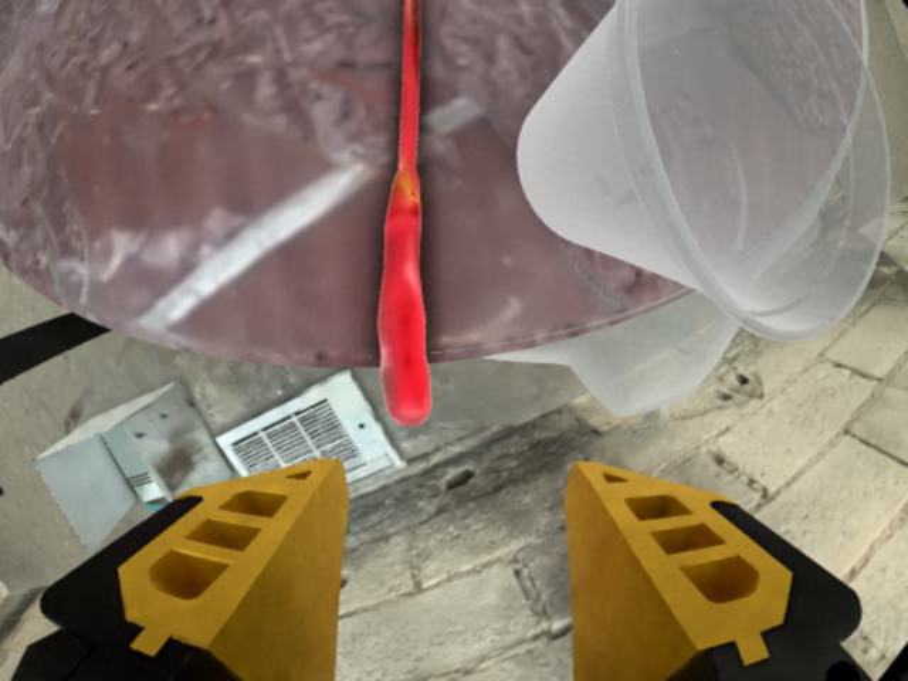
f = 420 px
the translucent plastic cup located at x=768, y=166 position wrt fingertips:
Right 129 millimeters, up 76 millimeters, forward 81 millimeters
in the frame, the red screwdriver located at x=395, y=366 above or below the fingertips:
Above
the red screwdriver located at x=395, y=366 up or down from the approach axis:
Down
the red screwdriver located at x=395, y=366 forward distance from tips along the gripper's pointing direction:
88 millimeters
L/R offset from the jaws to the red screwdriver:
Left 28 millimeters
